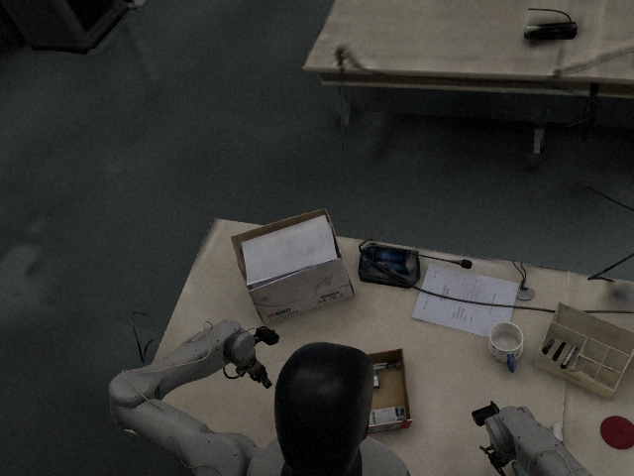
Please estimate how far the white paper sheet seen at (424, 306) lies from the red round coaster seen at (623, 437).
Around 2.2 ft.

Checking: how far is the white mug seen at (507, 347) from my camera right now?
Around 6.2 ft.

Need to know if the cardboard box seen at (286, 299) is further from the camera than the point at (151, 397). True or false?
True.

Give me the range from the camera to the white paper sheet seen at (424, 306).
Around 6.6 ft.

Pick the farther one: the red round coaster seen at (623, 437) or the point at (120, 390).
The red round coaster seen at (623, 437).

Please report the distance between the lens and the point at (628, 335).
Around 5.7 ft.

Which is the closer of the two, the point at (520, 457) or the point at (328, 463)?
The point at (328, 463).

